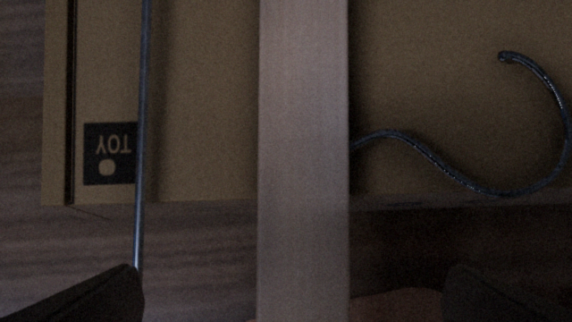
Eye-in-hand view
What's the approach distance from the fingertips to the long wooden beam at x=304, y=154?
72 mm
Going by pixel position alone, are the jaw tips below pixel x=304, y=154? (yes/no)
Yes
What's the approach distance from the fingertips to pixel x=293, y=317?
35 mm
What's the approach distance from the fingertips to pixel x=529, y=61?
100 mm
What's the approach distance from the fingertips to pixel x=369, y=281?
88 mm
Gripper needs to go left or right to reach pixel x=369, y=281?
Right
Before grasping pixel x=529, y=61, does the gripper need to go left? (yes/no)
No
